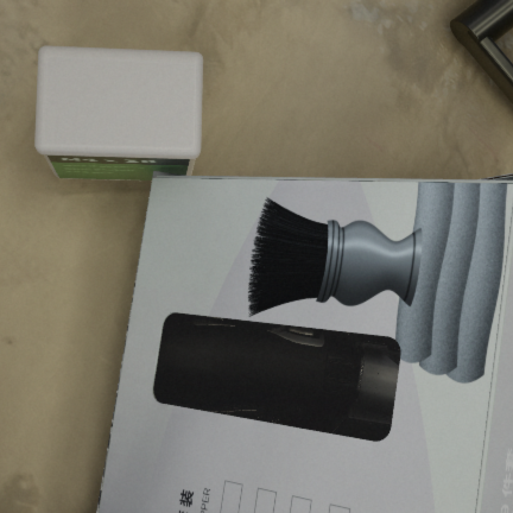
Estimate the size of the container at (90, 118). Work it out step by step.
Physical span ≈ 8.4 cm
Edges: (36, 99), (201, 106)
Span in the image = √((201 - 36)² + (106 - 99)²) = 165 px
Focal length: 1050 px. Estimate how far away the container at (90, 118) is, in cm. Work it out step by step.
Distance from the camera = focal length · physical span / span in the image = 1050 · 8.4 / 165 = 53.5 cm
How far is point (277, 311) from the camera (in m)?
0.522
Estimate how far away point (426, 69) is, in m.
0.677
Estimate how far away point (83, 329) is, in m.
0.633
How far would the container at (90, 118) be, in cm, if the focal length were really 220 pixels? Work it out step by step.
Distance from the camera = focal length · physical span / span in the image = 220 · 8.4 / 165 = 11.2 cm
